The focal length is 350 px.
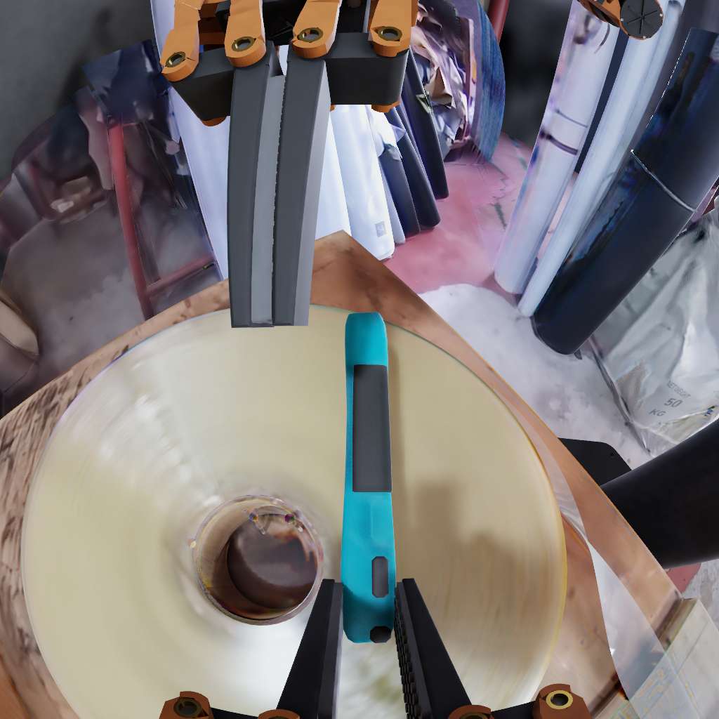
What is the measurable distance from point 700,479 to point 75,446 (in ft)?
1.812

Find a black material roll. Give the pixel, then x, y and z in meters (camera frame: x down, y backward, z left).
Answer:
(648, 213), at (-0.436, -0.734, -0.860)

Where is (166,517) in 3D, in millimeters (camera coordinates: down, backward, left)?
(101, -186, 124)

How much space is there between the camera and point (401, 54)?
64 millimetres

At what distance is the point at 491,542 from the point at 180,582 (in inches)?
7.54

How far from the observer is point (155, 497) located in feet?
0.629

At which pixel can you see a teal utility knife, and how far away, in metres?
[366, 515], 0.124 metres

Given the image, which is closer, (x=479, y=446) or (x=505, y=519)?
(x=505, y=519)

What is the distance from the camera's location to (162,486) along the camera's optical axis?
0.644ft

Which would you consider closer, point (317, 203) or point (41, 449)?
point (317, 203)

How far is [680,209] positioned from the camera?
652 mm

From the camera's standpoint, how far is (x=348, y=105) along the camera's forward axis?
105.0 centimetres

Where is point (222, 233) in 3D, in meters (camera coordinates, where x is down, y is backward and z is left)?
(-0.412, -1.041, 0.446)

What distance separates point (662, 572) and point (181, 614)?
1.282ft

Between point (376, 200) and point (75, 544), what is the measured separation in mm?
1426

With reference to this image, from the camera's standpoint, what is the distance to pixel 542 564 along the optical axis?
0.173 m

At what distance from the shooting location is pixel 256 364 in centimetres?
25.0

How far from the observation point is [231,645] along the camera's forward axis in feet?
0.479

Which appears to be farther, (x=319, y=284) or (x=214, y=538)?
(x=319, y=284)
